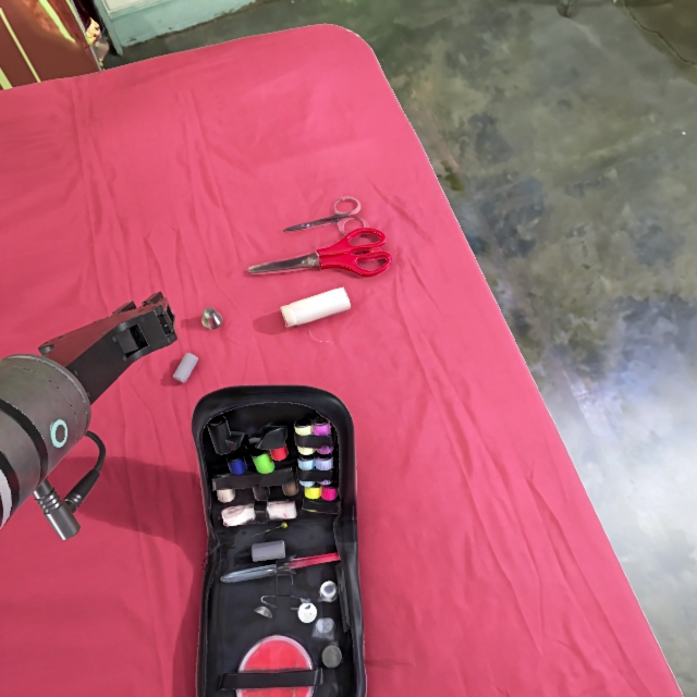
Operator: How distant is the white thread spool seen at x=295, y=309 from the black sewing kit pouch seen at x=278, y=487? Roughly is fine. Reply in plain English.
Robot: The real-world distance between the black sewing kit pouch seen at x=278, y=487 and the white thread spool seen at x=295, y=309 is approximately 7 in.
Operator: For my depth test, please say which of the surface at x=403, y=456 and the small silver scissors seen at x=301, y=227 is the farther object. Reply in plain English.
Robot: Of the surface at x=403, y=456 and the small silver scissors seen at x=301, y=227, the more distant from the viewpoint is the small silver scissors seen at x=301, y=227.
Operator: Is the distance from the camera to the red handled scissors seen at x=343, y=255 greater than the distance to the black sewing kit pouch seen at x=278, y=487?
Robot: Yes
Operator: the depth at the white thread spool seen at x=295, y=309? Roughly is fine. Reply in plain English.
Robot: From where the picture was taken, the white thread spool seen at x=295, y=309 is about 21 in away.
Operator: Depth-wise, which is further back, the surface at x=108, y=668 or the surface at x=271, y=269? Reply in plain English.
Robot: From the camera's viewpoint, the farther of the surface at x=108, y=668 and the surface at x=271, y=269 is the surface at x=271, y=269.
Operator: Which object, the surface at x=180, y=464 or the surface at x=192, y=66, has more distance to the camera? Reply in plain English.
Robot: When the surface at x=180, y=464 and the surface at x=192, y=66 are compared by camera distance, the farther is the surface at x=192, y=66.
